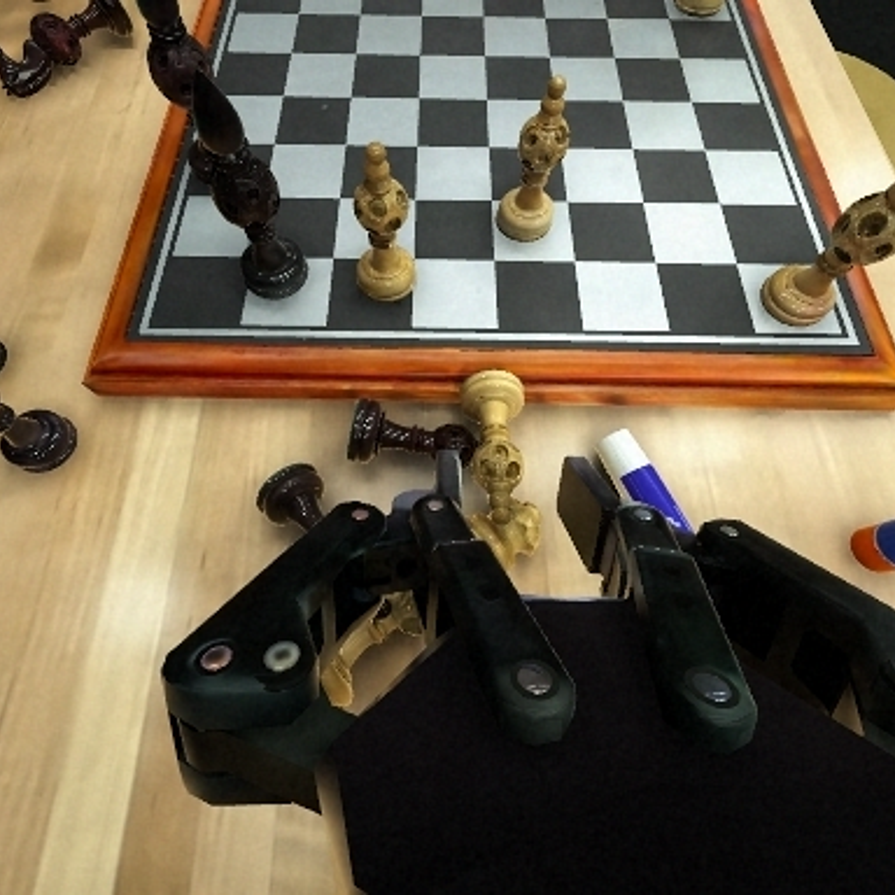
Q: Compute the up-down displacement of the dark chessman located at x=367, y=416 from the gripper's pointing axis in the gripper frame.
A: 9 mm up
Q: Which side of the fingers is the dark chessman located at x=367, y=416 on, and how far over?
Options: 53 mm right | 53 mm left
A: 53 mm left
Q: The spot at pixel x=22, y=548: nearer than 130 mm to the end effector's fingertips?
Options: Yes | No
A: No
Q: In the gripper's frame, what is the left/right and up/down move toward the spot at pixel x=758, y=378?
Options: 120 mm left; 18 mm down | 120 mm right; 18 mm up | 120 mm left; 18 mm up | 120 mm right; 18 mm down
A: 120 mm right; 18 mm up
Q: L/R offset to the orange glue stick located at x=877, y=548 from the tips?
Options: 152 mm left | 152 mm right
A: 152 mm right
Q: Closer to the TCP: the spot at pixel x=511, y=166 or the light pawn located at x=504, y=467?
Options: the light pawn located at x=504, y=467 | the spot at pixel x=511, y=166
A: the light pawn located at x=504, y=467
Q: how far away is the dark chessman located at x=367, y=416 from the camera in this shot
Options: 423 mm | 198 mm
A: 198 mm
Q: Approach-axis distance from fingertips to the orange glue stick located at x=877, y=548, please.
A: 15 mm
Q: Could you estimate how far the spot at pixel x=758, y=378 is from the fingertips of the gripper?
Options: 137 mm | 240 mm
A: 137 mm
